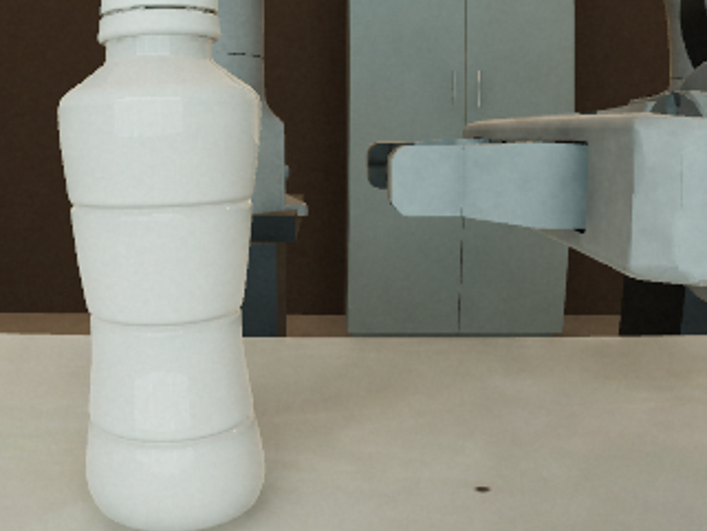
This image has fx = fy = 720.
Input: Compared with the surface at (183, 344), is the surface at (602, 247) farther from the camera?
Output: nope
Input: Camera distance of the surface at (238, 320) (centimeters)? Answer in a sentence.
Output: The camera is separated from the surface at (238, 320) by 23.5cm.
Input: Is the distance from the camera to the surface at (247, 120) greater than the distance to the surface at (534, 172)?
Output: yep
